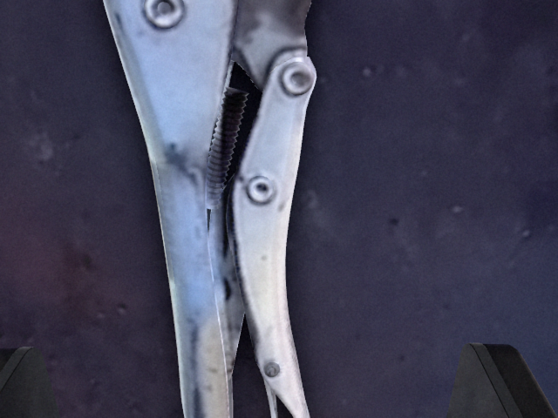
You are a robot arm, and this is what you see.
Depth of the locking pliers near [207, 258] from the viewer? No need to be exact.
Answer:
14 centimetres
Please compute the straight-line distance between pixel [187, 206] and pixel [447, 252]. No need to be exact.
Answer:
8 centimetres
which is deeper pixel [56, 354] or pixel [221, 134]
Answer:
pixel [56, 354]
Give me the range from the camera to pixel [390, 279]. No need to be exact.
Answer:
16 centimetres
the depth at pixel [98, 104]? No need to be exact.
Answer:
15 centimetres
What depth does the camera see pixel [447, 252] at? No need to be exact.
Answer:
16 centimetres
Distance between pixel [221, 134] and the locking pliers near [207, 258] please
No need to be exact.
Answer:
4 centimetres
